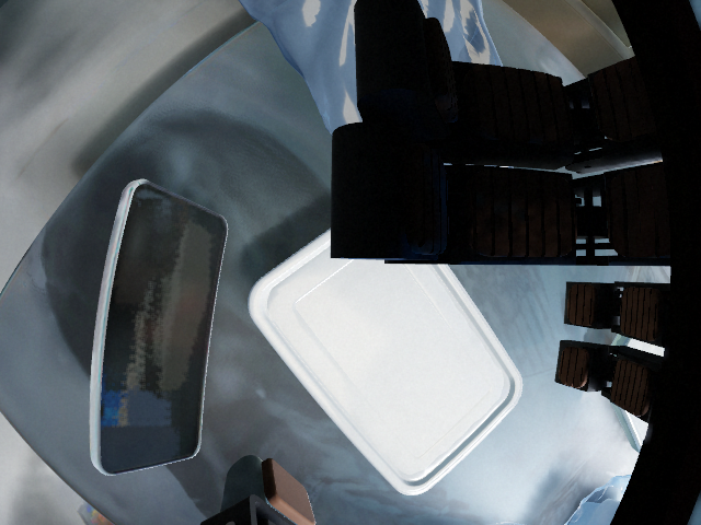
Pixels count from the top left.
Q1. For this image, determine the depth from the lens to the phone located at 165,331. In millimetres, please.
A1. That's 159 mm.

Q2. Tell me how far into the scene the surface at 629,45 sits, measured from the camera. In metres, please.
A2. Close to 0.303 m.

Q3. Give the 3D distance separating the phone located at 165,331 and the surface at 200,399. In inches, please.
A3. 1.9 in

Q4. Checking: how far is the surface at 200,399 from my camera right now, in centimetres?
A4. The depth is 18.0 cm.

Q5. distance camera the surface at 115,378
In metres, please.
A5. It's about 0.130 m away.

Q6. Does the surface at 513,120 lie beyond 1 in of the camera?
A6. Yes

